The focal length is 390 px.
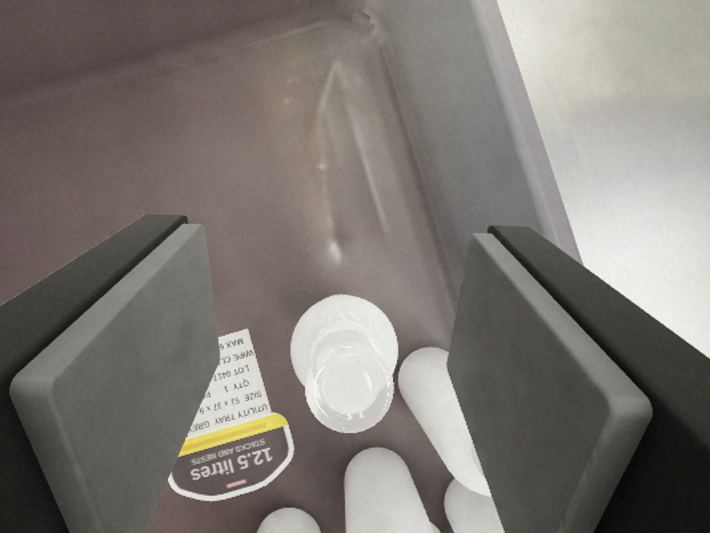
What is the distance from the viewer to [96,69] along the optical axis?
0.233 meters

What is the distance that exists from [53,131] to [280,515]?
271 mm

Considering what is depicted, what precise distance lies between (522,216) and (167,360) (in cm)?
16.0

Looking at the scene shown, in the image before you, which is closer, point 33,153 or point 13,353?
point 13,353

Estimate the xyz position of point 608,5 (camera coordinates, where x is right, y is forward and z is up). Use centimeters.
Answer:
(16.5, 26.5, 17.0)

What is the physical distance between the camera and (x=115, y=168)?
23.9cm

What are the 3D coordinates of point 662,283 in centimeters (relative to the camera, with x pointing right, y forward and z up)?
(19.1, 25.4, -1.1)

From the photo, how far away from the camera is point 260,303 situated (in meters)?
0.238

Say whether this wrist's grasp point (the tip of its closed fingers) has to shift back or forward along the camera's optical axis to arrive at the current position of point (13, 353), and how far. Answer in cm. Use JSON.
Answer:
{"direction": "back", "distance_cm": 3.8}

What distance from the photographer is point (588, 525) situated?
0.117 ft

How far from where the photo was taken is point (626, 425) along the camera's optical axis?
30 mm

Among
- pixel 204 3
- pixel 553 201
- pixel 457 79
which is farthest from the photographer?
pixel 204 3

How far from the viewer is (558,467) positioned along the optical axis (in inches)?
1.43

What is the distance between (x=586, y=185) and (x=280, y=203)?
0.194 meters

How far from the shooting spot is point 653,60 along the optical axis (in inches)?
10.39

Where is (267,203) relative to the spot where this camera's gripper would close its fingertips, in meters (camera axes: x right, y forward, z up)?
(-0.052, 0.175, 0.045)

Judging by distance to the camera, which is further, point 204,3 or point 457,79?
point 204,3

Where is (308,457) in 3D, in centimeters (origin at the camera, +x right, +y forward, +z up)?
(-2.8, 23.3, -11.4)

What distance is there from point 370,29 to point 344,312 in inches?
7.93

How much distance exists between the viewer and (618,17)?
0.265 meters

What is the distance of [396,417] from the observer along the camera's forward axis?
237 mm

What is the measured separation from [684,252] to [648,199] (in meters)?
0.040

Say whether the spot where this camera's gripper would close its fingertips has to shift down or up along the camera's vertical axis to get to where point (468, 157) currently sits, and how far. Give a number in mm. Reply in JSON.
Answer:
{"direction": "up", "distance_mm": 60}

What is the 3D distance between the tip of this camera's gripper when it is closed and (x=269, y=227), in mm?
184

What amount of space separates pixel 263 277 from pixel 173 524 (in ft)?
0.506

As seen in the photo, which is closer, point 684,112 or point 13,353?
point 13,353

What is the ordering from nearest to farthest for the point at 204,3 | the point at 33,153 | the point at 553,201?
the point at 553,201, the point at 204,3, the point at 33,153
